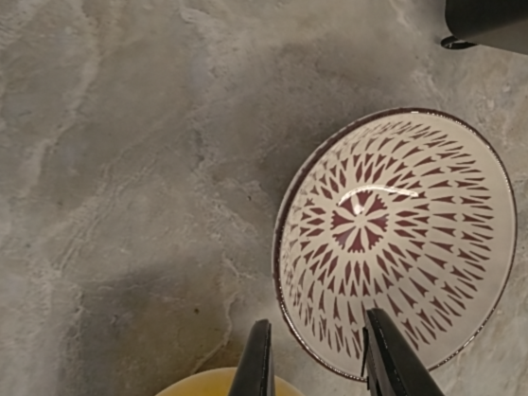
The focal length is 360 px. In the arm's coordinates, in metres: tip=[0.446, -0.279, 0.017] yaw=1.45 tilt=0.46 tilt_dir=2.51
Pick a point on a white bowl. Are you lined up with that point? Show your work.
White bowl: at (423, 175)
Going straight down, the gripper lands at: (283, 274)
Gap right in the image ≈ 0.083 m
Gap up in the image ≈ 0.027 m
Image right, in the arm's axes = (cos(yaw), sin(yaw)) = (cos(1.45), sin(1.45)) = (0.121, 0.993)
Image up, in the arm's axes = (-sin(yaw), cos(yaw)) = (-0.993, 0.121)
Move = gap right × image right + gap up × image up = 0.083 × (0.121, 0.993) + 0.027 × (-0.993, 0.121) = (-0.017, 0.086) m
Target = tip + move = (0.446, -0.279) + (-0.017, 0.086) = (0.429, -0.193) m
Length of the move = √((-0.017)² + 0.086²) = 0.088 m
Lined up (within 0.02 m)? 0.088 ≥ 0.02, so no
